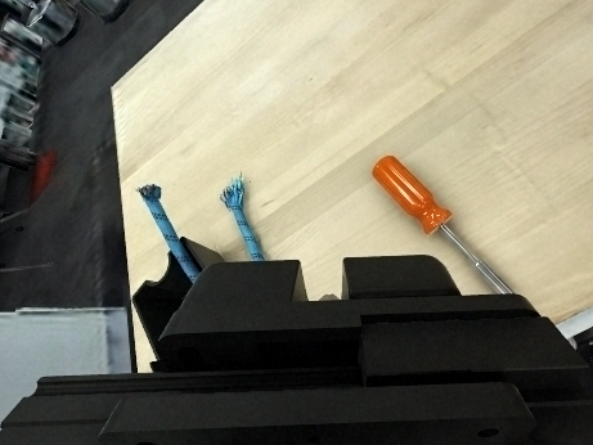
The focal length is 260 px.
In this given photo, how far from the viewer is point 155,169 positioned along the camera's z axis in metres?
0.502

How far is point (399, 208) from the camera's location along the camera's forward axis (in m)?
0.261

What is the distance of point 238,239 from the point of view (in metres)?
0.359

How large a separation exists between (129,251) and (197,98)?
11.45 inches

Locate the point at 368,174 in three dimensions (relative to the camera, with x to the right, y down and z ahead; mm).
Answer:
(84, -55, 290)

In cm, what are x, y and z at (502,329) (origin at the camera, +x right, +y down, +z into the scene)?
(3.0, 1.6, 3.5)

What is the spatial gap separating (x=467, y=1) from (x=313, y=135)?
0.809 feet

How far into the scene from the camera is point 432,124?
267mm

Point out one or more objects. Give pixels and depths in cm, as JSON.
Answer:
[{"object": "blue rope", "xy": [151, 197], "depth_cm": 30.0}, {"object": "orange screwdriver", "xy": [403, 194], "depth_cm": 23.3}]

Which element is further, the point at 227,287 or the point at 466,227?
the point at 466,227

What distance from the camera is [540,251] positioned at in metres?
0.192

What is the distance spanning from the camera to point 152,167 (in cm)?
50.7

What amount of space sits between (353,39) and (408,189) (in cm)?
26.5

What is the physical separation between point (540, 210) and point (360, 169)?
6.83 inches

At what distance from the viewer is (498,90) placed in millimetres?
241

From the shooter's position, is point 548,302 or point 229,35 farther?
point 229,35

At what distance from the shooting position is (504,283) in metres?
0.192

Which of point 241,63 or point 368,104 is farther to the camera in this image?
point 241,63
